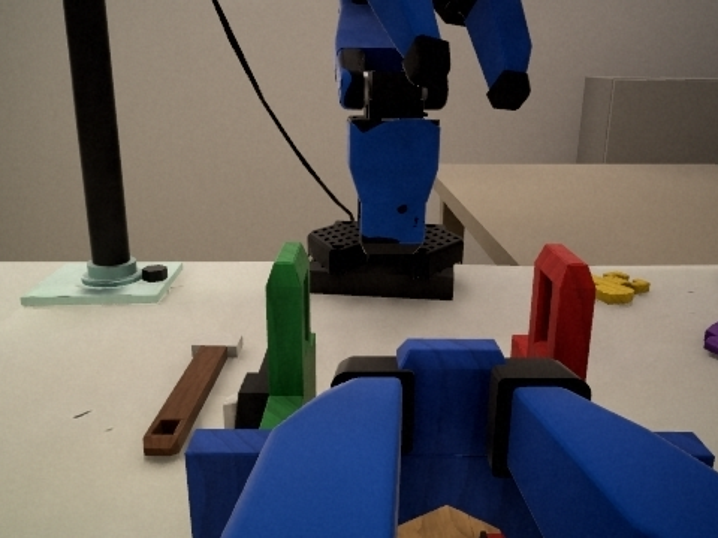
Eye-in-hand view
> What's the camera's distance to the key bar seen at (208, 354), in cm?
32.8 cm.
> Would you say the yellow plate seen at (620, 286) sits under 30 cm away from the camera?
No.
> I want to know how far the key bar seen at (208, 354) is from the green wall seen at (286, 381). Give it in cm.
20.7 cm.
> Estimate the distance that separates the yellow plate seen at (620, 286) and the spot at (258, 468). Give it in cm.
41.5 cm.
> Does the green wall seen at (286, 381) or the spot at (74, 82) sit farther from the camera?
The spot at (74, 82).
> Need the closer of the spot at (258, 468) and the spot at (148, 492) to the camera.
The spot at (258, 468).
